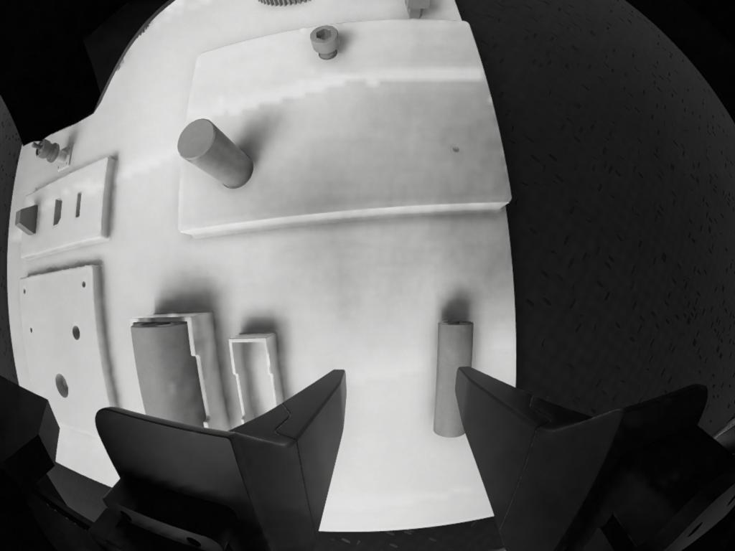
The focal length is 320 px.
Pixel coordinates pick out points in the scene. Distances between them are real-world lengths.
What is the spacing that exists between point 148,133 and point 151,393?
14.5cm

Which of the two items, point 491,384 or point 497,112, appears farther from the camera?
point 497,112

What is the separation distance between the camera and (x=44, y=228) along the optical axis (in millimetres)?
138

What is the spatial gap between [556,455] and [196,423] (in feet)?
0.444

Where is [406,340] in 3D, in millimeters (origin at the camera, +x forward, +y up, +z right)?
(137, -29, 17)

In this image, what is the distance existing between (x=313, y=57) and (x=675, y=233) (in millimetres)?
243

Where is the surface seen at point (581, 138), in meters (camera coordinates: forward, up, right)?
(0.143, 0.079, 0.123)

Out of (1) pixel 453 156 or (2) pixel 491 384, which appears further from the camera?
(1) pixel 453 156

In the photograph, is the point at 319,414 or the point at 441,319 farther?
the point at 441,319

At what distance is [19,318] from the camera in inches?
5.78

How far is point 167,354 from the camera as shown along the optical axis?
11.1 centimetres

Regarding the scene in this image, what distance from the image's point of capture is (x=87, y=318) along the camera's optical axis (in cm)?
13.5

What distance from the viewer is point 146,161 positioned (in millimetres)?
144

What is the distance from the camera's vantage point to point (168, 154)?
0.470ft

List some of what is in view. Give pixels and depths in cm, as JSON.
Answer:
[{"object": "small grey block", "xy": [25, 222], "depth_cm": 12.7}, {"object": "dark grey stepped cylinder", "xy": [47, 148], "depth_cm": 12.4}, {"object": "small grey bolt", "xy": [321, 40], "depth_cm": 11.3}]

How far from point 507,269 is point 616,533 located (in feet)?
0.394

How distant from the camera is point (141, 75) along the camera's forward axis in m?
0.146

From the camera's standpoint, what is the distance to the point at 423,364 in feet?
0.448
